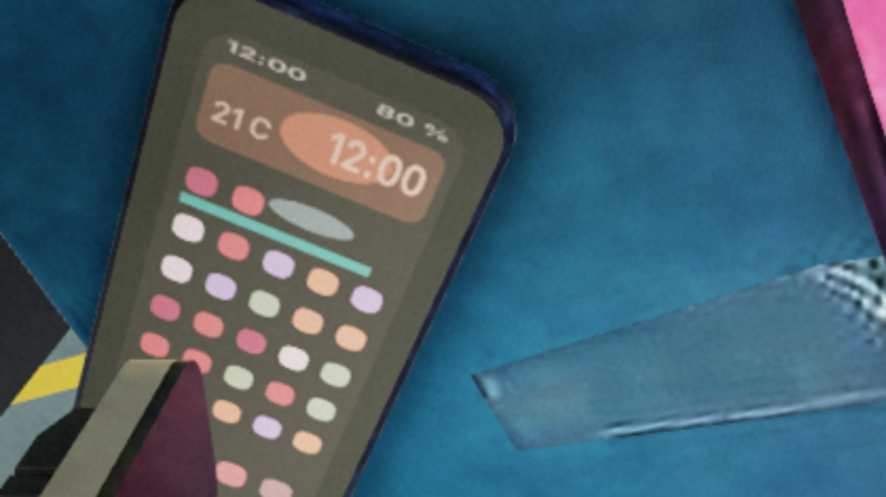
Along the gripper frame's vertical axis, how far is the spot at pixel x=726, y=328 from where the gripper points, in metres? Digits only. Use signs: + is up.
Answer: -0.071
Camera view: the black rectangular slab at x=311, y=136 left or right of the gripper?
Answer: left
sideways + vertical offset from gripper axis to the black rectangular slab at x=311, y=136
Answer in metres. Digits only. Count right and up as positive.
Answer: [-0.059, -0.016]
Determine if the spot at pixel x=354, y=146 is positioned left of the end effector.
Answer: Yes
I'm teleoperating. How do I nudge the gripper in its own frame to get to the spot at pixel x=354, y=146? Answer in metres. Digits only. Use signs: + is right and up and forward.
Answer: [-0.049, -0.019, 0.131]
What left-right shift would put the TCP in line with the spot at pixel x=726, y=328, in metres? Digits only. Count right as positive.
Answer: 0.043
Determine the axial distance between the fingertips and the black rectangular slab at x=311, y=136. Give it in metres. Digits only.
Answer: 0.131
